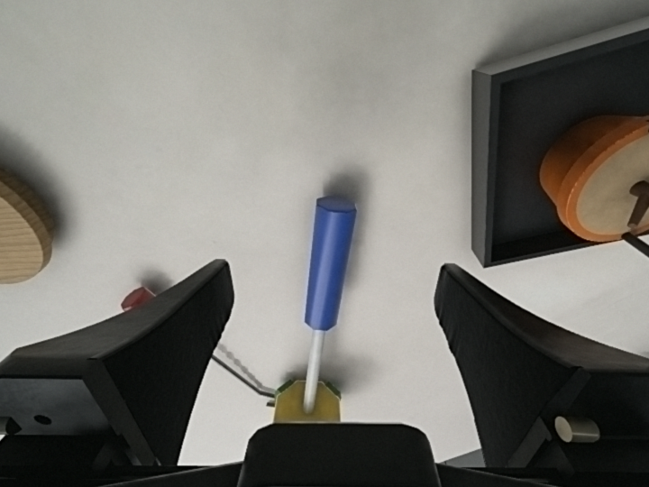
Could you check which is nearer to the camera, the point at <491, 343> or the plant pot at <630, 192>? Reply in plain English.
The point at <491, 343> sits closer.
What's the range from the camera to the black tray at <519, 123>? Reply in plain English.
139mm, roughly.
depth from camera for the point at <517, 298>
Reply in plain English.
The camera is 215mm from the point at <517, 298>.
